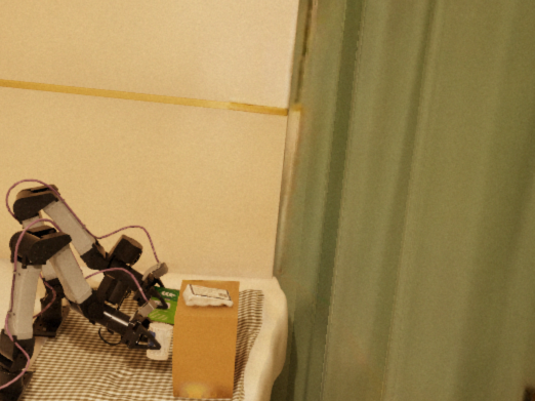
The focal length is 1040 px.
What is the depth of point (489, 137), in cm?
325.6
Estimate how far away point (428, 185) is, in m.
3.311
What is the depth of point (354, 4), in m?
3.258
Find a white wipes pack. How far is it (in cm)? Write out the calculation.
Location: (213, 295)
Endpoints: (182, 295), (229, 296)
Size in the image = √((229 - 182)² + (296 - 295)²) = 47 px
Actual size ≈ 12.2 cm
Depth = focal length × actual size / size in the image = 1040 × 12.2 / 47 = 270.0 cm
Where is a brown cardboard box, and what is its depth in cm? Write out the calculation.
Location: (198, 338)
Endpoints: (173, 337), (235, 340)
Size in the image = √((235 - 173)² + (340 - 337)²) = 62 px
Actual size ≈ 15.8 cm
Depth = focal length × actual size / size in the image = 1040 × 15.8 / 62 = 265.0 cm
